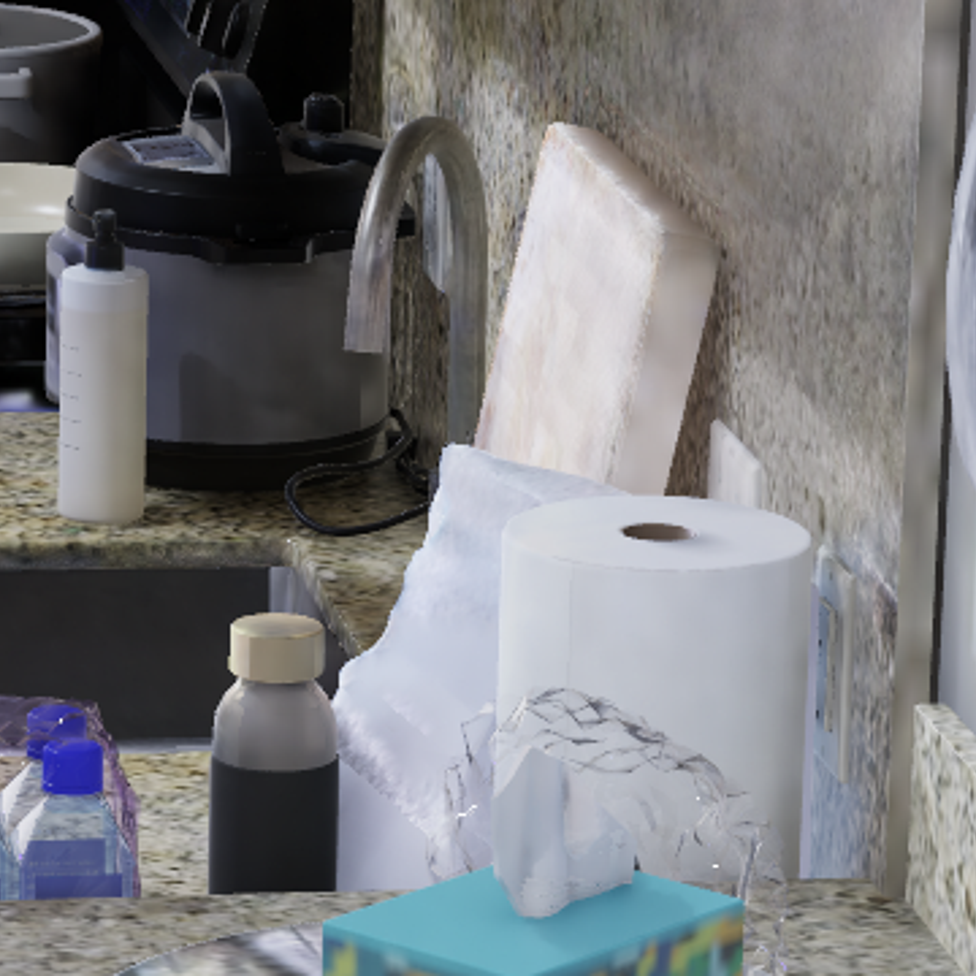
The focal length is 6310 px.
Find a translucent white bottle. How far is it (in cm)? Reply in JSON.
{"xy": [104, 353], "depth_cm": 440.6}
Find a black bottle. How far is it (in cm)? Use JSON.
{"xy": [258, 847], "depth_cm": 329.6}
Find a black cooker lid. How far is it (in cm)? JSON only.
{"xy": [153, 191], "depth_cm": 448.0}
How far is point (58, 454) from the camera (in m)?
4.64
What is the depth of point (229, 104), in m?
4.51
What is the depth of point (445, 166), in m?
4.08
